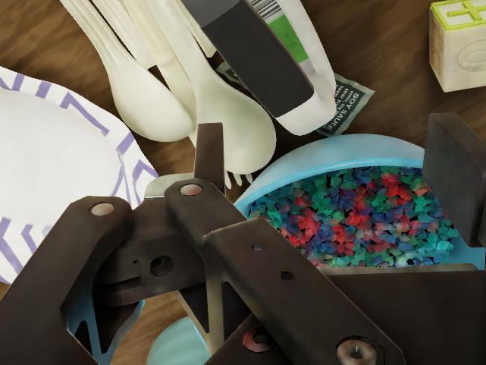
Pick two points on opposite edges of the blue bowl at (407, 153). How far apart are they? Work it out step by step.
Actual size ~ 8.1 cm
Edges: (247, 188), (410, 142)
Size in the image = sqrt((410 - 247)**2 + (188 - 142)**2) = 169 px
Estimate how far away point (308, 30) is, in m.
0.237
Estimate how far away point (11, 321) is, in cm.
8.9
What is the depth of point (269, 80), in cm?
21.1
